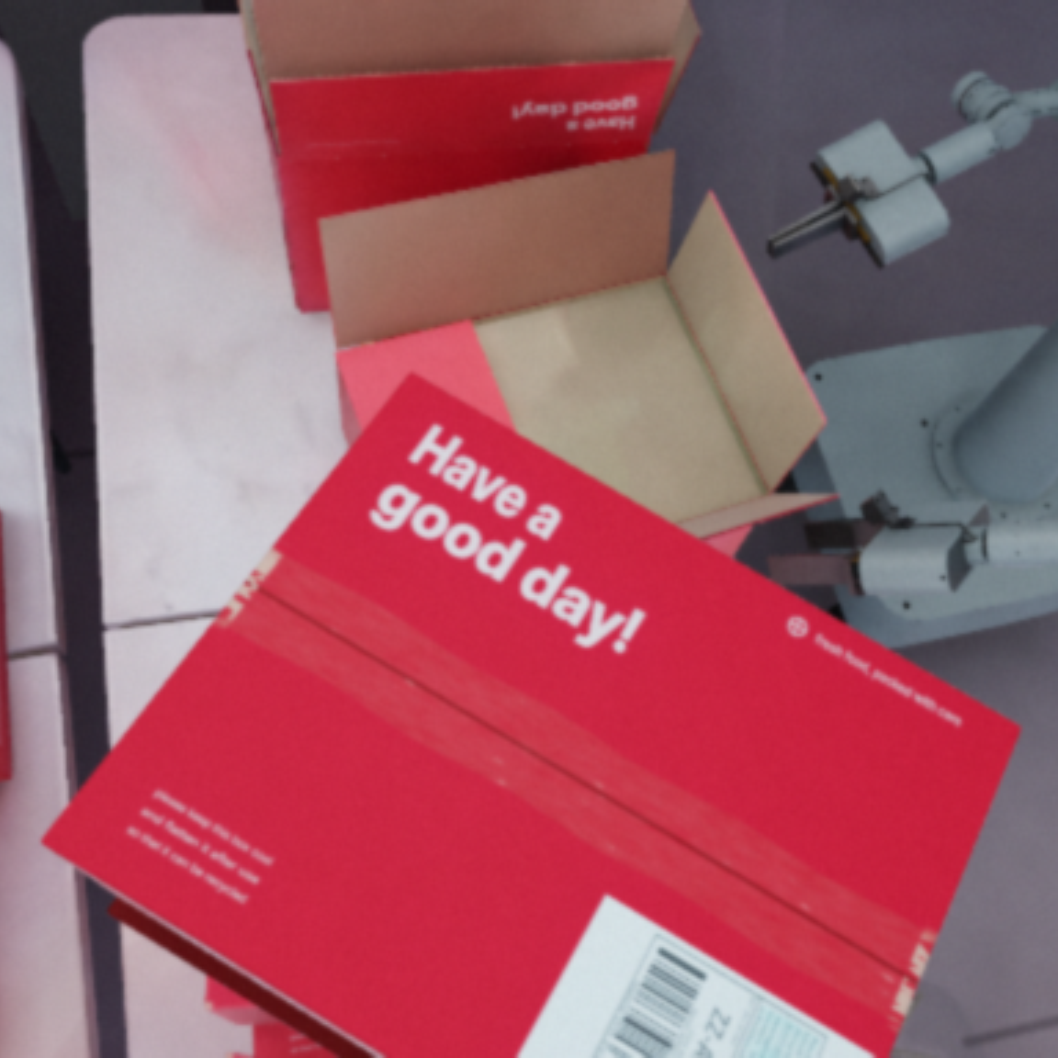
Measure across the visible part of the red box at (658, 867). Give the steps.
Physical size: about 40.0 cm
Edge pixels: (220, 612), (906, 1012)
Size in the image = sqrt((906 - 220)^2 + (1012 - 612)^2) = 794 px
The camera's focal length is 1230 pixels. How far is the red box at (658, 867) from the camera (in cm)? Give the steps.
Depth = focal length * physical size / size in the image = 1230 * 40.0 / 794 = 62.0 cm
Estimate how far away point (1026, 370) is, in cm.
187.4
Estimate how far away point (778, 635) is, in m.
0.682
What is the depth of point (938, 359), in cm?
219.5
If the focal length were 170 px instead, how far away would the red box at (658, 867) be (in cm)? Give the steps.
Depth = focal length * physical size / size in the image = 170 * 40.0 / 794 = 8.6 cm
